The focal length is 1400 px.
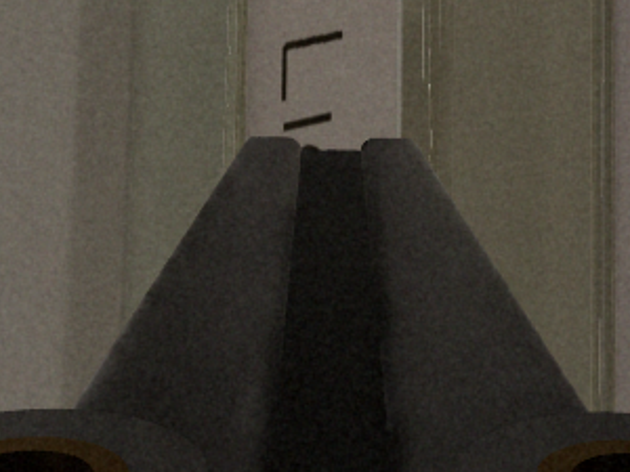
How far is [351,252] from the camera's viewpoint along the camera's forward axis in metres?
0.081

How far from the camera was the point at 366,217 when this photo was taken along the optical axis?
0.089 metres

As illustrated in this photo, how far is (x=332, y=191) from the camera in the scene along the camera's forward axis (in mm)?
96

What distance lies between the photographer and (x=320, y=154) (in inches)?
4.22

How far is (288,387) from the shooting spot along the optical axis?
6.1 cm

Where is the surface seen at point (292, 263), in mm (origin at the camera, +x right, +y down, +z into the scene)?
(-1, 2, 79)

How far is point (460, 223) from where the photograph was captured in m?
0.085

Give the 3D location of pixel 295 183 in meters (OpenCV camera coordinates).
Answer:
(-0.001, -0.004, 0.097)

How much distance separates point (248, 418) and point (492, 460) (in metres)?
0.017

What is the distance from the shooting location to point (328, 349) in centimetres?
6.6

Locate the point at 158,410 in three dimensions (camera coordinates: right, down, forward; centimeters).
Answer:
(-0.6, 0.7, 5.6)

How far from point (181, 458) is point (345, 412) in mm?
18

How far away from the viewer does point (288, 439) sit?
0.056 m

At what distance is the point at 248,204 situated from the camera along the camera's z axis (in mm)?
88
